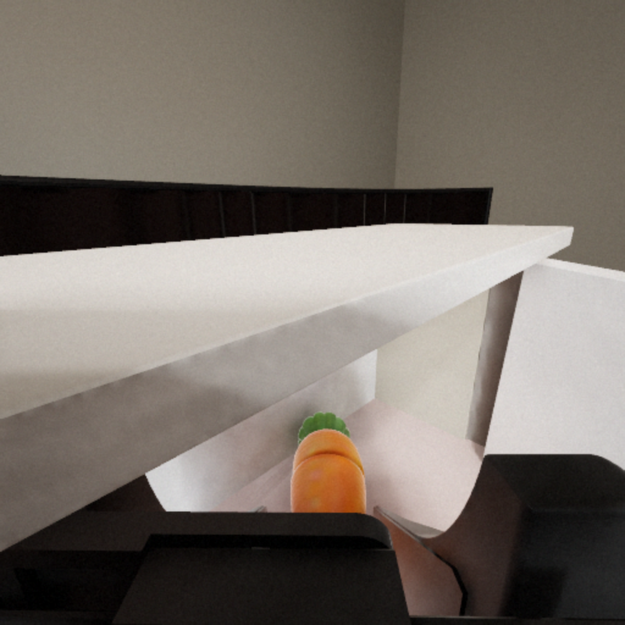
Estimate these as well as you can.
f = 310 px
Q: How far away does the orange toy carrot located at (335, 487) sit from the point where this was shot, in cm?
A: 13.3 centimetres
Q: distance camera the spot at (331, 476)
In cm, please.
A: 13.8 centimetres
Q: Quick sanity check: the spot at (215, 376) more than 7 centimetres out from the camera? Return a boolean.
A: False
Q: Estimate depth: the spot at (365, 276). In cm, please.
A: 6.1 centimetres
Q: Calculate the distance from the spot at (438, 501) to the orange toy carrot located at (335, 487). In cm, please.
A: 7.0 centimetres
